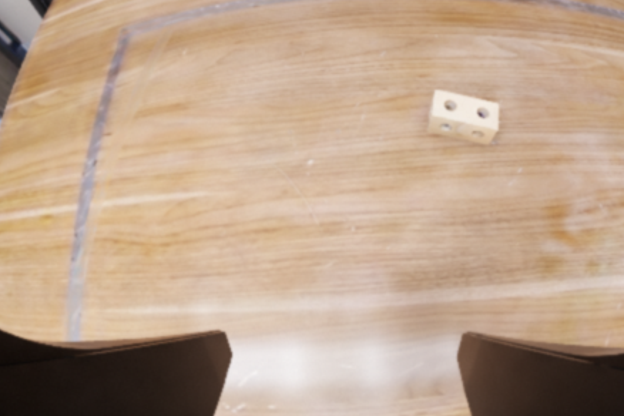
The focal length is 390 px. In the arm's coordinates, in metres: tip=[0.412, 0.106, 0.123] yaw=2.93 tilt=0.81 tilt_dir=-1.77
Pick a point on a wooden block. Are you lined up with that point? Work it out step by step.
Wooden block: at (450, 116)
Where the gripper would land if lowered straight down: (354, 335)
Error right in the image ≈ 0.084 m
Error up in the image ≈ 0.183 m
Image right, in the arm's axes = (cos(yaw), sin(yaw)) = (cos(2.93), sin(2.93)) = (-0.978, 0.210)
Image up, in the arm's axes = (-sin(yaw), cos(yaw)) = (-0.210, -0.978)
Move = error right * image right + error up * image up = 0.084 * (-0.978, 0.210) + 0.183 * (-0.210, -0.978) = (-0.121, -0.161) m
Target = tip + move = (0.412, 0.106) + (-0.121, -0.161) = (0.291, -0.055) m
Distance to move = sqrt((-0.121)^2 + (-0.161)^2) = 0.201 m
Lined up (within 0.02 m)? 0.201 >= 0.02, so no
